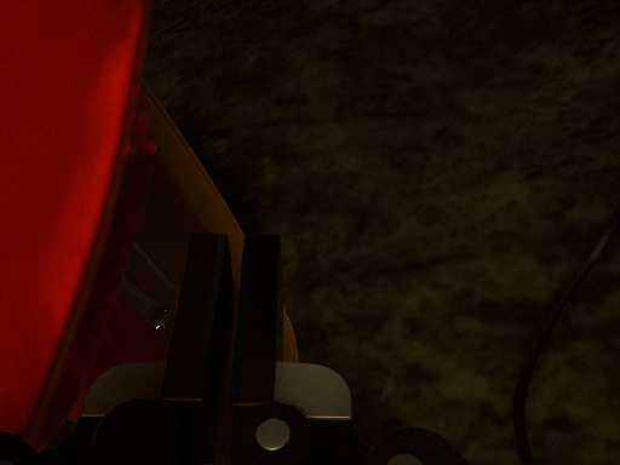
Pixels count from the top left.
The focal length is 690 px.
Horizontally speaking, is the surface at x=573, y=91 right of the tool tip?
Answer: Yep
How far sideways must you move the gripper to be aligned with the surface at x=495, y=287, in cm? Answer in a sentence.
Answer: To be in line with the surface at x=495, y=287, the fingertips should slide 11.4 cm right.
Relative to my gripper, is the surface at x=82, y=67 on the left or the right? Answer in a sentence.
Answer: With the gripper as reference, the surface at x=82, y=67 sits to the left.
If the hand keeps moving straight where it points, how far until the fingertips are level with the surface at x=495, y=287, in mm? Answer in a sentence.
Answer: The fingertips would draw level with the surface at x=495, y=287 after a forward move of 148 mm.
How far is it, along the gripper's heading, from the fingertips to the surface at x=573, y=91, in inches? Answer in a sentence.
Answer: Projected onto the approach axis, the distance from the fingertips to the surface at x=573, y=91 comes to 10.7 in.
